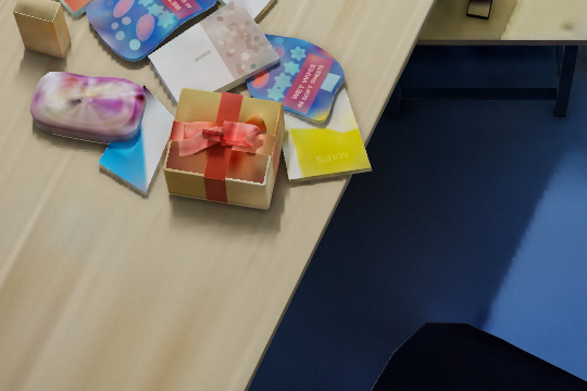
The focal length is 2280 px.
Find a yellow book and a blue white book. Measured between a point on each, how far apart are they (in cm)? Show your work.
Yellow book: pixel (331, 148), depth ≈ 443.4 cm
Blue white book: pixel (138, 153), depth ≈ 445.6 cm
Gap across the image ≈ 37.5 cm
Depth gap = 445.6 - 443.4 = 2.2 cm
Distance = √(gap across the image² + depth gap²) = √(37.5² + 2.2²) = 37.6 cm
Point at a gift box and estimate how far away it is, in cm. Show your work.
Pixel: (236, 129)
Opposite edges: (169, 137), (279, 158)
Span in the image = √((279 - 169)² + (158 - 137)²) = 112 px
True span ≈ 21.5 cm
Depth = focal length · true span / span in the image = 2280 · 21.5 / 112 = 437.7 cm
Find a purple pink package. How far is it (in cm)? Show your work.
Pixel: (94, 114)
Opposite edges: (31, 99), (143, 115)
Span in the image = √((143 - 31)² + (115 - 99)²) = 113 px
True span ≈ 22.2 cm
Depth = focal length · true span / span in the image = 2280 · 22.2 / 113 = 447.9 cm
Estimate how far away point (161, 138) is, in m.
4.466
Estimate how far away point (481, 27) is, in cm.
485.0
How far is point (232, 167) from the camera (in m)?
4.317
